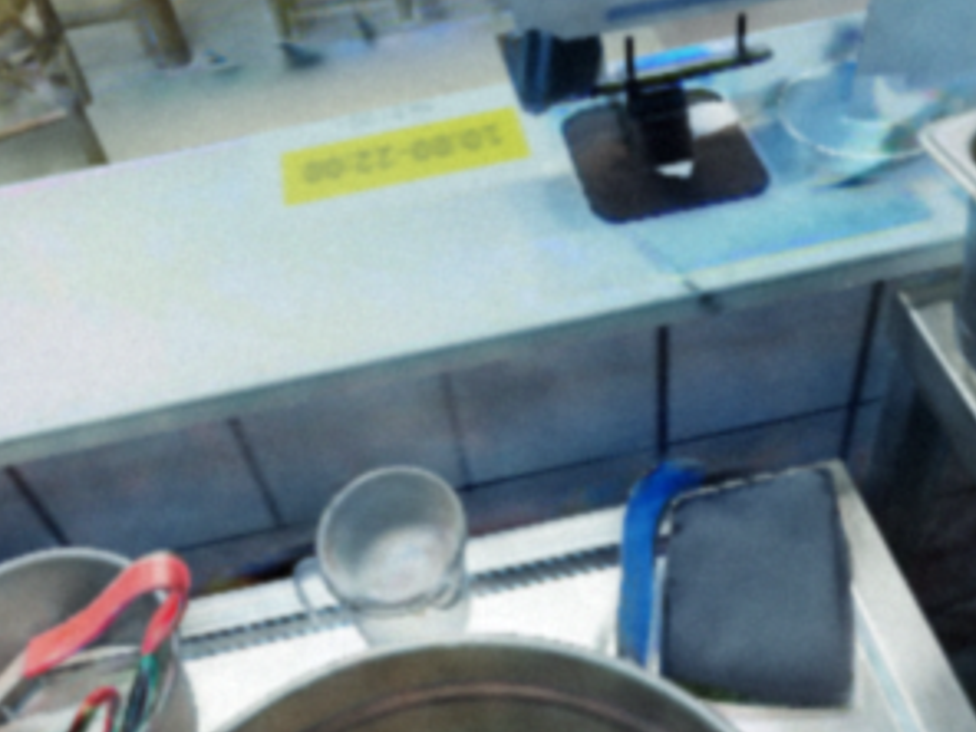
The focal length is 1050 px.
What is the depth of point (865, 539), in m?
0.694
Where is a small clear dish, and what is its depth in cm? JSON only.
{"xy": [855, 146], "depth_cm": 73.9}
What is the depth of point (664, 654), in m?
0.636
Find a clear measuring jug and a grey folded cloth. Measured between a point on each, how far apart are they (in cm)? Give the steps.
Clear measuring jug: at (367, 539), depth ≈ 65.0 cm
Grey folded cloth: at (743, 598), depth ≈ 65.5 cm
Difference across the image ≈ 23.7 cm
Depth difference = 65.5 - 65.0 = 0.5 cm
Distance = √(difference across the image² + depth difference²) = √(23.7² + 0.5²) = 23.7 cm
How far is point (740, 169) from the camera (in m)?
0.744
